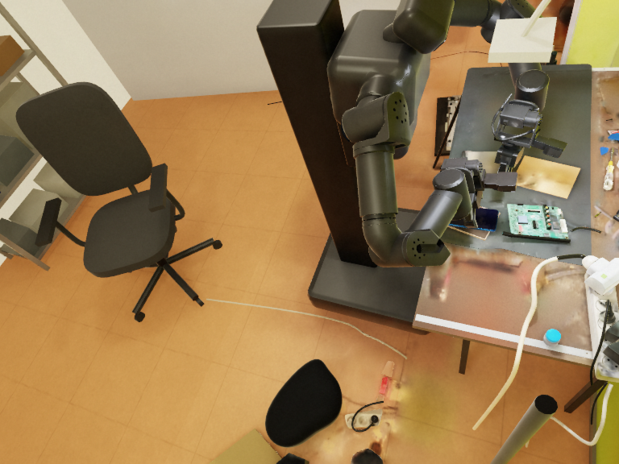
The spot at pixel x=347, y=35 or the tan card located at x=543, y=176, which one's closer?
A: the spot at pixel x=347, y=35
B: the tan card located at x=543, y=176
A: the spot at pixel x=347, y=35
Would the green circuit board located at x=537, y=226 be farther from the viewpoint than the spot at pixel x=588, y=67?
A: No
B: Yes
A: No
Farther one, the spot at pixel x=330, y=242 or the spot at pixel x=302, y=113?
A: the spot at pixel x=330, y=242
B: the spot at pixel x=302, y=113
A: the spot at pixel x=330, y=242
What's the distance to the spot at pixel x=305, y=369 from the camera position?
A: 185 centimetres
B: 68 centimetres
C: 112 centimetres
A: 185 centimetres
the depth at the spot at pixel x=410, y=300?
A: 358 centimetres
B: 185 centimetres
B: 185 centimetres
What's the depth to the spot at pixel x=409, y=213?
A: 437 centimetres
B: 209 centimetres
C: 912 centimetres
B: 209 centimetres
